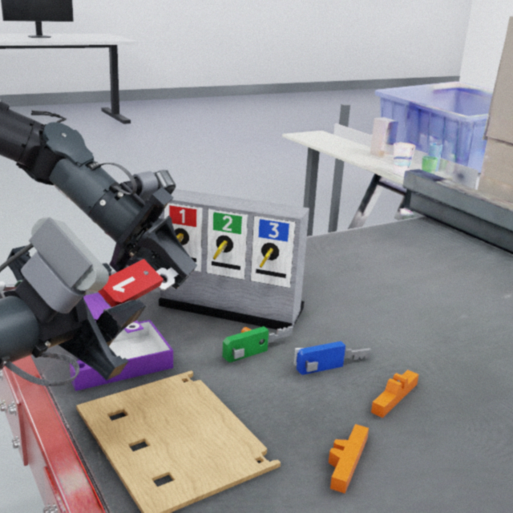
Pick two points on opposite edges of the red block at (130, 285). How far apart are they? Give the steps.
Actual span ≈ 3.6 cm
Endpoints: (122, 269), (137, 298)
Span in the image = sqrt((137 - 122)^2 + (298 - 269)^2) = 33 px
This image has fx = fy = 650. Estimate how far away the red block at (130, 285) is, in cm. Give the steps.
Depth = focal length * actual span / span in the image = 650 * 3.6 / 33 = 70.9 cm
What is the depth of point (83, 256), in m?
0.554
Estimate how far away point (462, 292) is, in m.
1.117
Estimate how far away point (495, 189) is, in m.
1.495
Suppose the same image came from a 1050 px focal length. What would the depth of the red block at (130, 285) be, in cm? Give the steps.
Depth = focal length * actual span / span in the image = 1050 * 3.6 / 33 = 114.5 cm
